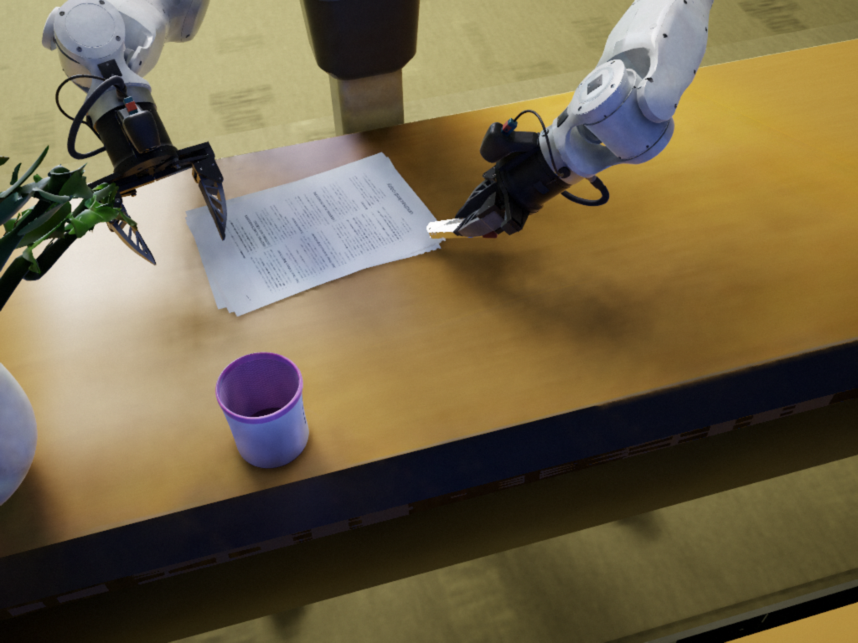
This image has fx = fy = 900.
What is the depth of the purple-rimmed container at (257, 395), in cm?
97.8
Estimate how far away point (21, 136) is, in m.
2.64
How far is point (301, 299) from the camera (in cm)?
112.7
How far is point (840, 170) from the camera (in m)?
1.27
